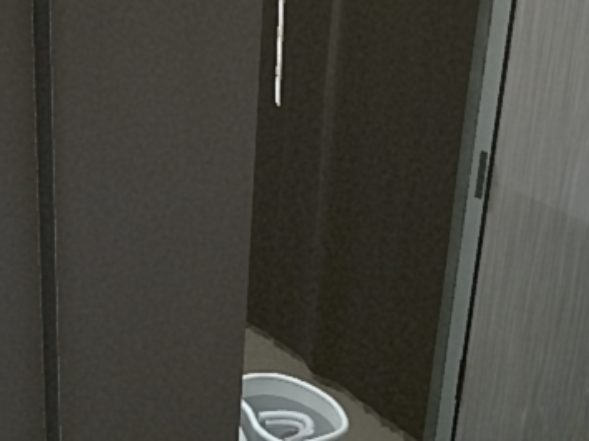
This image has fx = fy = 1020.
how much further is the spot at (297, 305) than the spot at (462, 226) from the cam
around 2 ft
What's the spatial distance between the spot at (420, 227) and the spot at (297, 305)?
around 2 ft
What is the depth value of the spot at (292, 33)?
around 10 ft
